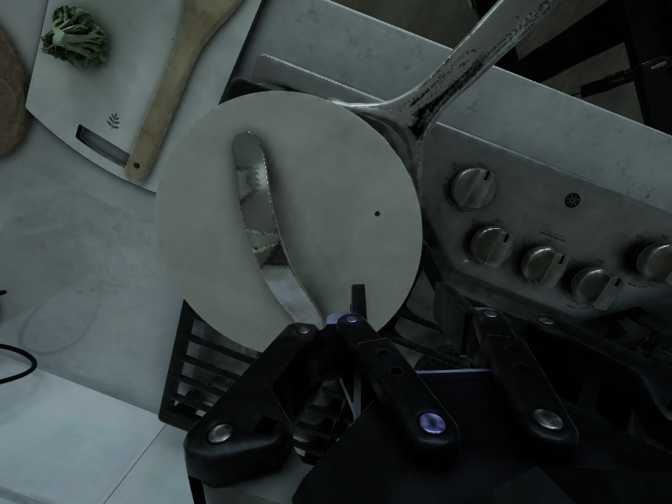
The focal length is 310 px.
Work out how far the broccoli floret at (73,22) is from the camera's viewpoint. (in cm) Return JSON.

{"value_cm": 34.6}

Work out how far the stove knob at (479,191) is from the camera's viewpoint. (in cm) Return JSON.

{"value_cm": 31.1}

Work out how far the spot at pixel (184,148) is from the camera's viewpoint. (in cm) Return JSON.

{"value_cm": 22.3}

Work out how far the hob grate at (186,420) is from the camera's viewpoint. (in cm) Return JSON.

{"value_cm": 46.2}

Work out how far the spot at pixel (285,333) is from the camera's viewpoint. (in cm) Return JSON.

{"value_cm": 11.5}

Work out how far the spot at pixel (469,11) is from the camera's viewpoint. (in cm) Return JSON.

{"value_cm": 107.2}

